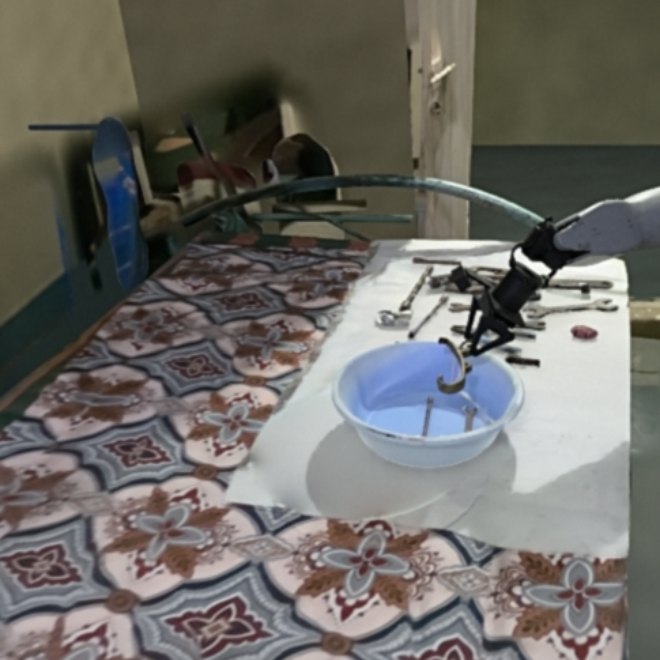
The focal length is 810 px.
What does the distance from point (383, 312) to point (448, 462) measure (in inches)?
21.25

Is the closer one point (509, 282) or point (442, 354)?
point (509, 282)

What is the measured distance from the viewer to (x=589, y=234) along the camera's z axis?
1.28 meters

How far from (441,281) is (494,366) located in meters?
0.46

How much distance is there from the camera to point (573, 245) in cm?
126.6

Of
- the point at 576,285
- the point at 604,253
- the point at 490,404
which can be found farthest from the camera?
the point at 576,285

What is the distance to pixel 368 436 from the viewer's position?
129.7 centimetres

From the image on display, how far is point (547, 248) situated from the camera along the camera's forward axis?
1275 millimetres

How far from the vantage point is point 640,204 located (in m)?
1.34

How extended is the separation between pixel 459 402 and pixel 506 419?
0.20 meters

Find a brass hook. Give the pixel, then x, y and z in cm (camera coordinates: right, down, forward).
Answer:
(463,354), at (22.7, 4.2, 136.9)

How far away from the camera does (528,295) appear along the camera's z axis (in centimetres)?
132.1

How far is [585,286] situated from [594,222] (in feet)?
1.64

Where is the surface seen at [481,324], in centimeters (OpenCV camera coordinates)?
(24.9, -0.9, 132.5)

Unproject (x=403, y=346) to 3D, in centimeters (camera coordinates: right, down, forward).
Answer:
(13.6, 3.0, 148.8)

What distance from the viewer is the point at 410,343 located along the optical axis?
1.49 meters

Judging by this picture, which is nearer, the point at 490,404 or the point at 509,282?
the point at 509,282

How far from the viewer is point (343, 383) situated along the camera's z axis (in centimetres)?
139.7

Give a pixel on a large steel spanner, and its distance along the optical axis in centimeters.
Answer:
(543, 312), 170.9 centimeters
